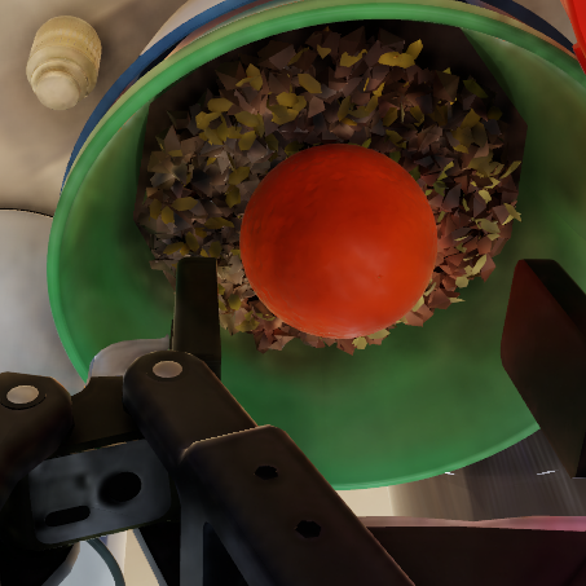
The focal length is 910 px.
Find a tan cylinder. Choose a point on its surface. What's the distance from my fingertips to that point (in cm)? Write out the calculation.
Where the fingertips would meet: at (359, 294), depth ≈ 16.9 cm
Tan cylinder: at (64, 40), depth ≈ 19.8 cm
Ahead = object depth - fingertip depth = 19.8 - 16.9 = 2.9 cm
Right of the fingertips ≈ -6.0 cm
Down from the fingertips ≈ -5.6 cm
Total distance = √(ahead² + right² + down²) = √(2.9² + (-6.0)² + (-5.6)²) = 8.7 cm
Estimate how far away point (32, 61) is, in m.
0.198
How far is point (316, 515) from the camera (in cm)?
8.8
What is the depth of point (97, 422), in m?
0.119
